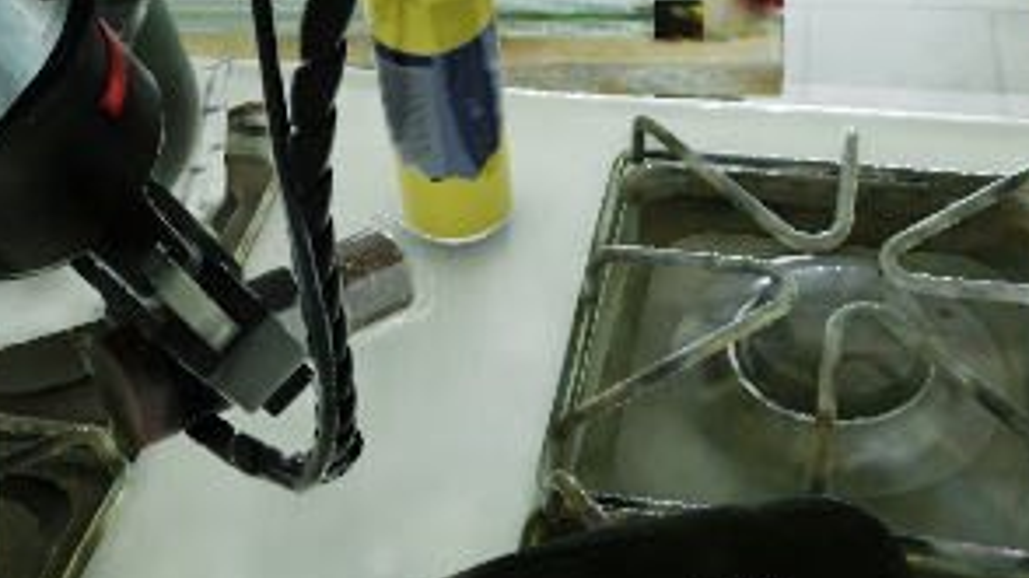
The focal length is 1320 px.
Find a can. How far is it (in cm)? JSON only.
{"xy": [414, 43], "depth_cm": 55.6}
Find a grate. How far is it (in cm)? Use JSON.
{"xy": [106, 516], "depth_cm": 53.9}
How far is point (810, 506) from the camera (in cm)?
44.9
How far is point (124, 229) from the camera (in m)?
0.353
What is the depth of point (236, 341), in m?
0.358
